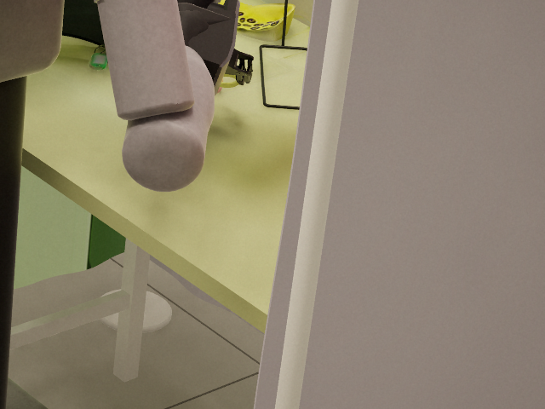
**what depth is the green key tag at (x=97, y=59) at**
About 9.2 feet.

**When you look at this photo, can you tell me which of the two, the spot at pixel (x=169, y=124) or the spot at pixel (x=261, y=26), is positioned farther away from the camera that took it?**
The spot at pixel (x=261, y=26).

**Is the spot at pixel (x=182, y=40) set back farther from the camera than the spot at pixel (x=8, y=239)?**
No.

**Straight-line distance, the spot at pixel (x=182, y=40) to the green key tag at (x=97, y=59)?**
About 2.2 feet.

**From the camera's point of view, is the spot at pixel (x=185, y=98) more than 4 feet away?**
Yes.

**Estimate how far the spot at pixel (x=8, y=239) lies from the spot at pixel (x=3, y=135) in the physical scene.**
About 0.5 feet.

